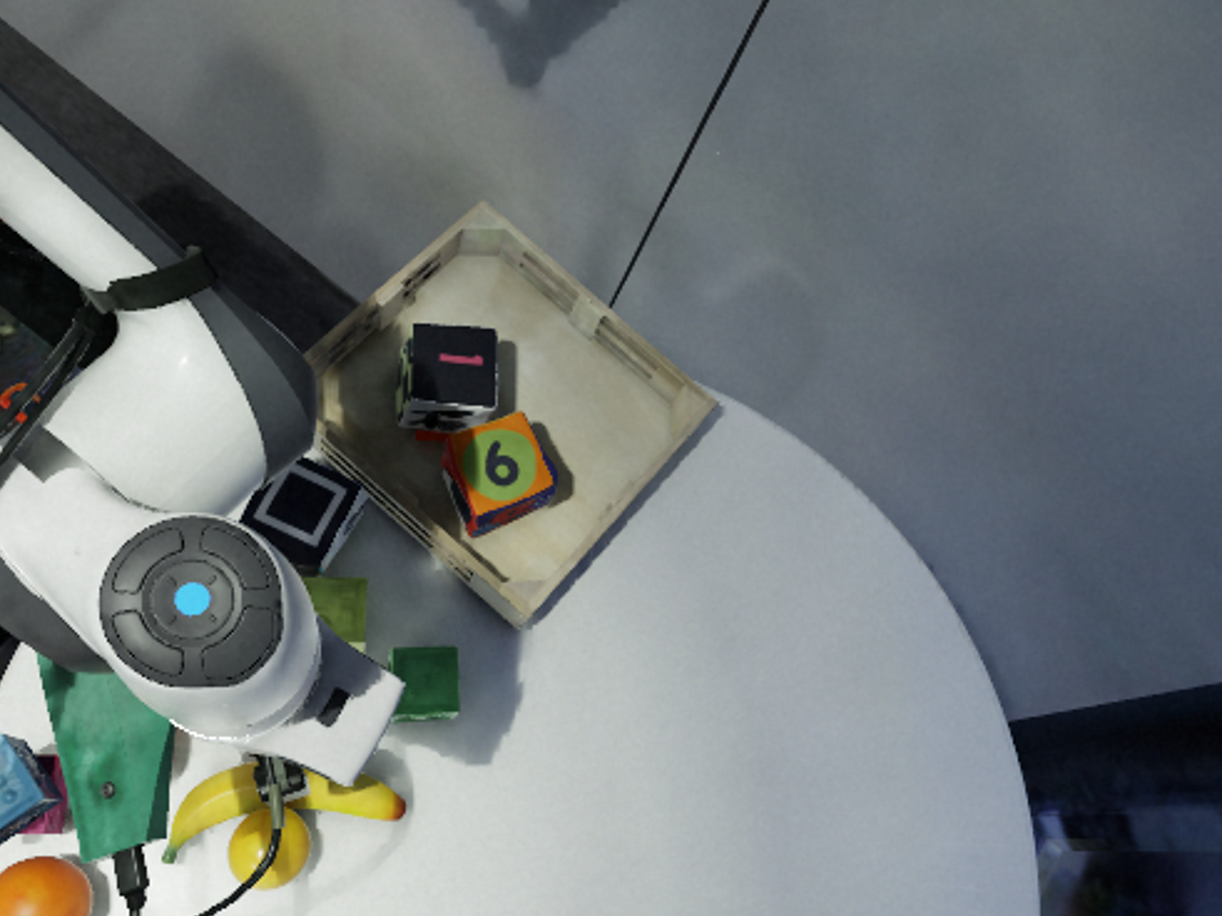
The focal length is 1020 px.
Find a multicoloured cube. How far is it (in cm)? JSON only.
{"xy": [513, 464], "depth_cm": 85.8}
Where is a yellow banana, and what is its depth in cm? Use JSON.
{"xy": [217, 790], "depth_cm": 77.1}
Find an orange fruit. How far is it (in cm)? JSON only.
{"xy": [43, 914], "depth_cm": 69.3}
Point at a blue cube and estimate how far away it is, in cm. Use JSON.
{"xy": [8, 767], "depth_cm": 68.5}
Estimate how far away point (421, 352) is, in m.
0.870
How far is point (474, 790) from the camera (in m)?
0.846
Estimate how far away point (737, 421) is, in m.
1.014
